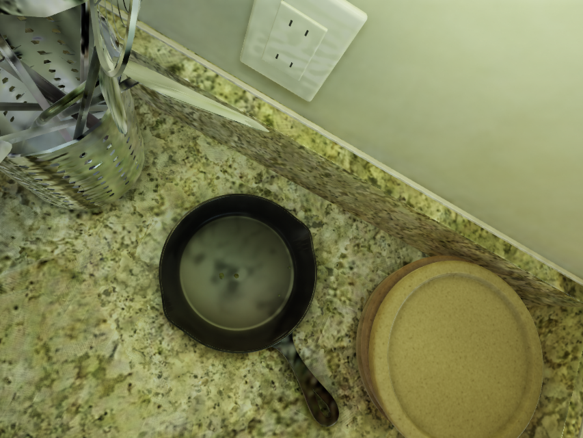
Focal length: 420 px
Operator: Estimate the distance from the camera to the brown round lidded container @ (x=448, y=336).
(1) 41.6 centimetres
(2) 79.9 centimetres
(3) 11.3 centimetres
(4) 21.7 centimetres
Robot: (1)
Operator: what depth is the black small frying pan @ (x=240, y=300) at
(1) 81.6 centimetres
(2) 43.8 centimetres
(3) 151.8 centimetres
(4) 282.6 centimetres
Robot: (2)
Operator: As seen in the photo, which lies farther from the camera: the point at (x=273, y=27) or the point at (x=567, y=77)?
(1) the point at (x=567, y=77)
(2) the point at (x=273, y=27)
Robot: (2)
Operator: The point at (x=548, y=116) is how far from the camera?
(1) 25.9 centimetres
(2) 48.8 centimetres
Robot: (1)
